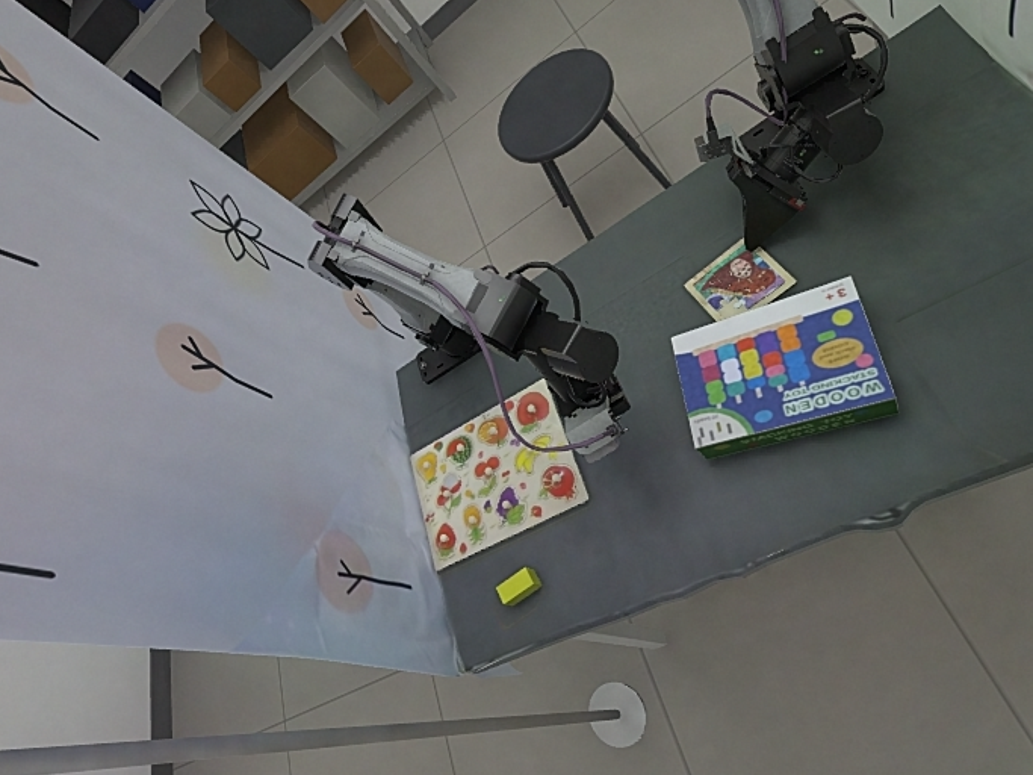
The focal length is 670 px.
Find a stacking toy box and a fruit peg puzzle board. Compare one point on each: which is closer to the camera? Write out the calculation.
Stacking toy box: at (811, 347), depth: about 81.0 cm
Fruit peg puzzle board: at (536, 509), depth: about 101.6 cm
Depths: 81.0 < 101.6
Closer: stacking toy box
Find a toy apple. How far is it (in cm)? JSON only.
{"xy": [534, 413], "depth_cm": 107.2}
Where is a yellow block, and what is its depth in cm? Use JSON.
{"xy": [507, 592], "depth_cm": 97.6}
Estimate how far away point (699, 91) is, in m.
1.99
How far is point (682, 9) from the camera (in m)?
2.13
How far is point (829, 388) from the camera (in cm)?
78.3
